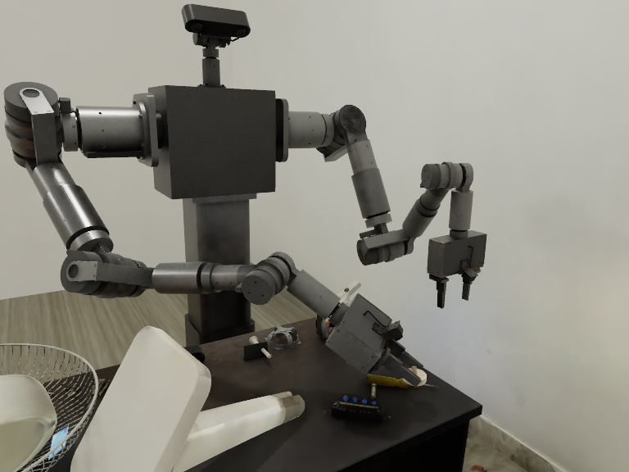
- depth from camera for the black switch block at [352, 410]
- I'd say 78.0 cm.
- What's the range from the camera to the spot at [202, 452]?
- About 59.9 cm.
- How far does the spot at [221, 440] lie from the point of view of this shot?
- Approximately 62.6 cm.
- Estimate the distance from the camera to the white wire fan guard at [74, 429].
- Roughly 60.9 cm from the viewpoint.
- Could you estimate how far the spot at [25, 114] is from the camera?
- The depth is 90.0 cm.
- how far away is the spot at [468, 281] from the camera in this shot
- 106.6 cm from the camera.
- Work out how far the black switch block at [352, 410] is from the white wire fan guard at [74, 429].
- 41.8 cm
